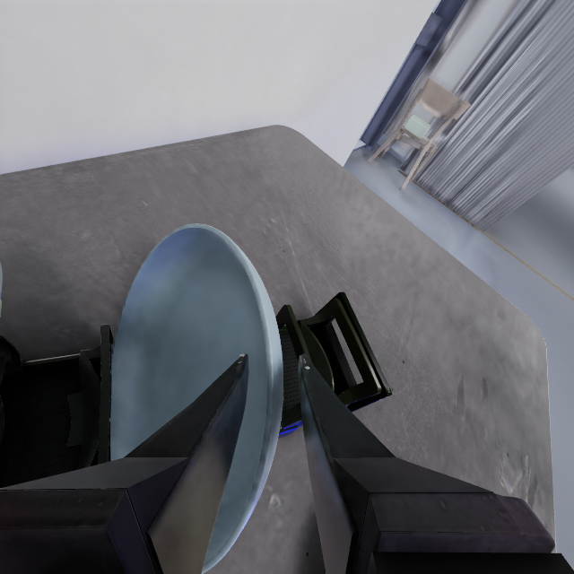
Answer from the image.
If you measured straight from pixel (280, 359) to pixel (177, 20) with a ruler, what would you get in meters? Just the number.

0.465

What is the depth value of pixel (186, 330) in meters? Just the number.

0.204

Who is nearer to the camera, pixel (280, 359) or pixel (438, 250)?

pixel (280, 359)

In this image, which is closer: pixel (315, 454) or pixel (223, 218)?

pixel (315, 454)

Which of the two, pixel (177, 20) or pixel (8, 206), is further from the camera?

pixel (177, 20)

